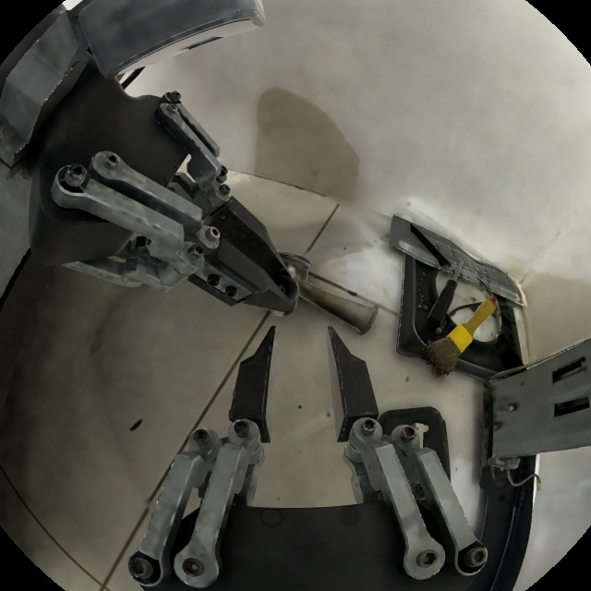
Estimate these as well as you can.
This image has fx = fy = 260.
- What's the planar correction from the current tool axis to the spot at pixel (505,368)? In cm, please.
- 27.2 cm to the right, then 12.7 cm down
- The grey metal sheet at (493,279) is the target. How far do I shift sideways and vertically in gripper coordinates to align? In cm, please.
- 31.3 cm to the right, then 6.4 cm down
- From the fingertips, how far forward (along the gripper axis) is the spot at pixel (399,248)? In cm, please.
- 21.0 cm
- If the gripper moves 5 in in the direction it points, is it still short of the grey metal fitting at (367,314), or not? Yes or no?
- No
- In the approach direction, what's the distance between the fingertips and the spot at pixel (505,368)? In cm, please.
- 5.6 cm
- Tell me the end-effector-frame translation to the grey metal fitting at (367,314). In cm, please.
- 6.6 cm to the right, then 5.7 cm down, then 9.0 cm forward
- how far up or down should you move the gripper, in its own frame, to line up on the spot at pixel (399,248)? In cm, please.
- 3.4 cm down
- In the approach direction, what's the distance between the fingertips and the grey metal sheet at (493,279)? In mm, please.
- 186 mm
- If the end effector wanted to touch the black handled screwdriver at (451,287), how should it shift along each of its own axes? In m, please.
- 0.196 m to the right, then 0.058 m down, then 0.146 m forward
